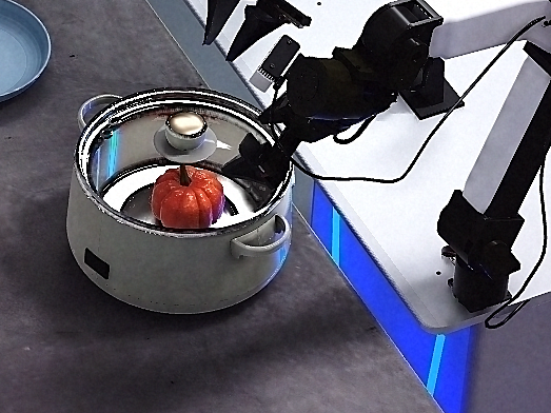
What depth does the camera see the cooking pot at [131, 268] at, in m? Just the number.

4.46

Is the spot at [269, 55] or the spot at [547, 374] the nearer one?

spot at [269, 55]

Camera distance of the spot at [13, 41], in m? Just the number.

4.84

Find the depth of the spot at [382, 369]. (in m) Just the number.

4.48

